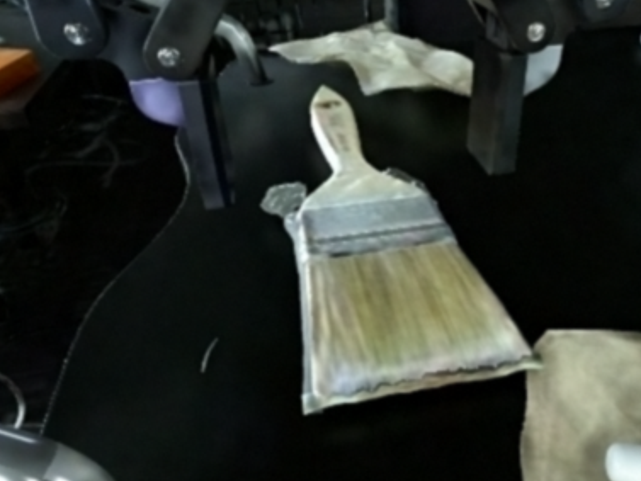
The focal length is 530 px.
<question>What's the length of the vector from the paint brush located at column 381, row 226 to pixel column 618, row 196 in metres? Answer in JSON.</question>
<answer>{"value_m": 0.108}</answer>
<question>What's the camera's distance to the paint brush located at column 381, row 226 in metres? Answer in JSON.</question>
<answer>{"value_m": 0.181}</answer>
<question>What's the distance from my viewpoint to the beige napkin located at column 378, row 68 in metres? Answer in JSON.</question>
<answer>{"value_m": 0.296}</answer>
<question>Need the farther of pixel column 458, row 155 and pixel column 175, row 4 from the camera. Answer in JSON.</question>
<answer>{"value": "pixel column 458, row 155"}</answer>
<question>distance from camera to pixel column 390, row 478 in metres? Answer in JSON.</question>
<answer>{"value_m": 0.125}</answer>
<question>I want to know how far pixel column 618, row 196 is from the camera. Measure in metres. Answer in JSON.</question>
<answer>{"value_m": 0.209}</answer>
<question>Depth check: which is nearer the camera, pixel column 62, row 435 or pixel column 412, row 130? Answer in JSON.</question>
<answer>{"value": "pixel column 62, row 435"}</answer>
